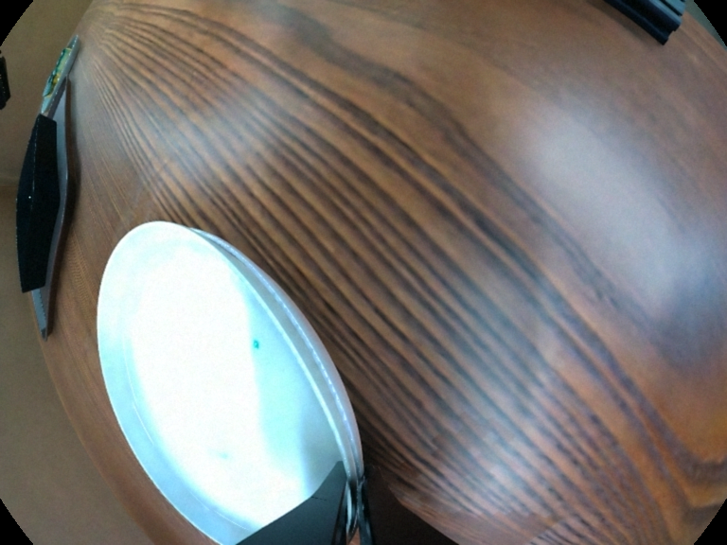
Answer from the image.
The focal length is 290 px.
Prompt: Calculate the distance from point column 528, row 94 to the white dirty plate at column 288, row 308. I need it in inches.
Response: around 4.6 inches

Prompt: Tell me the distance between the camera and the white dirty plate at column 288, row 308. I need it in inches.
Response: around 3.3 inches

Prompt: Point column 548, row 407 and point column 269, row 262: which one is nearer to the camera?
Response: point column 548, row 407

